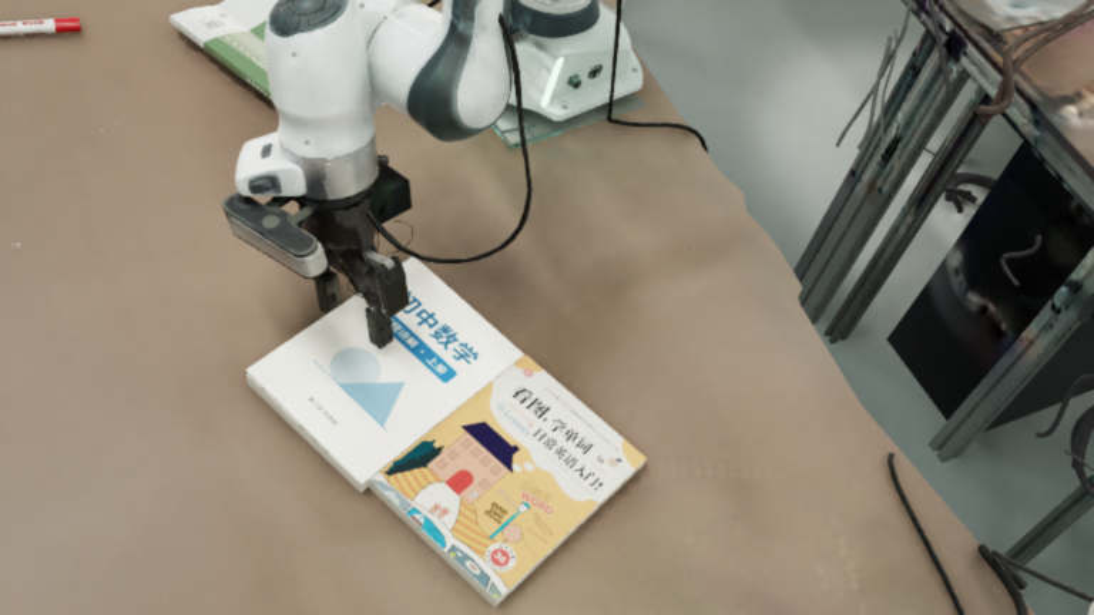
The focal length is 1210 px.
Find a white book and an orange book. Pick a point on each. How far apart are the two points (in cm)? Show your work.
White book: pixel (325, 376), depth ≈ 123.1 cm
Orange book: pixel (513, 503), depth ≈ 119.1 cm
Offset across the image ≈ 22.8 cm
Depth offset = 123.1 − 119.1 = 4.0 cm
Straight-line distance = √(offset across the image² + depth offset²) = √(22.8² + 4.0²) = 23.1 cm
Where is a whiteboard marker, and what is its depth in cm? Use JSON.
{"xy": [39, 26], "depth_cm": 146.5}
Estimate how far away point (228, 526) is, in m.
1.136
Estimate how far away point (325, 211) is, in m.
1.131
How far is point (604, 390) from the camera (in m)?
1.315
